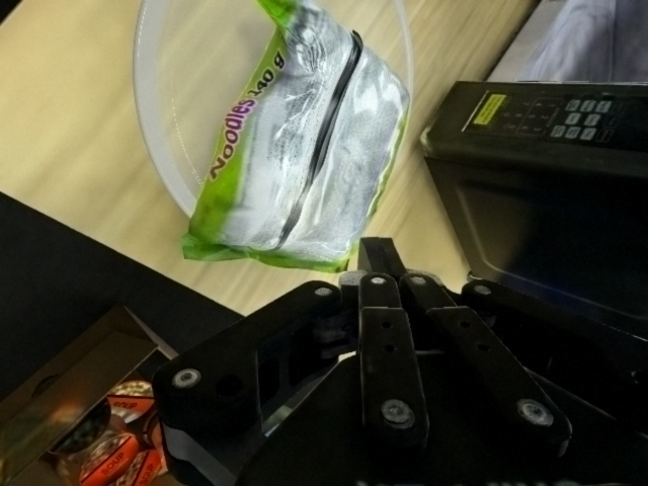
[request] Does the spot at pixel 407,13 lie farther from the camera than the spot at pixel 267,403?
A. No
B. Yes
[reply] B
[request] If you measured straight from the spot at pixel 70,342 to the spot at pixel 74,354 with a ruler, what would you get?
A. 48 mm
B. 103 mm
C. 220 mm
D. 22 mm
[reply] A
[request] Where along the depth axis is the spot at pixel 291,172, counting from the camera?
A. 509 mm
B. 236 mm
C. 1095 mm
[reply] B
